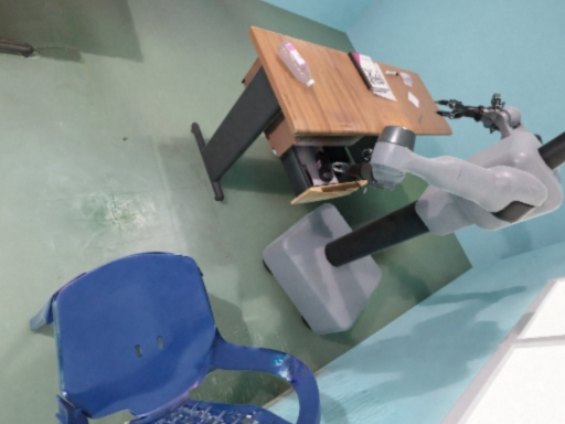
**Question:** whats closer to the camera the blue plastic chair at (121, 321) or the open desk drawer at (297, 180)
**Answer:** the blue plastic chair

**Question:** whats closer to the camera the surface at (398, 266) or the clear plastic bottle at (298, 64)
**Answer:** the clear plastic bottle at (298, 64)

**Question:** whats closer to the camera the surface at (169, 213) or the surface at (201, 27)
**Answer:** the surface at (169, 213)

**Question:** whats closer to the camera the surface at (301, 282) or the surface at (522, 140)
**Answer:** the surface at (522, 140)

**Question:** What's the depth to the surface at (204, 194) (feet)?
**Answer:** 5.2 ft

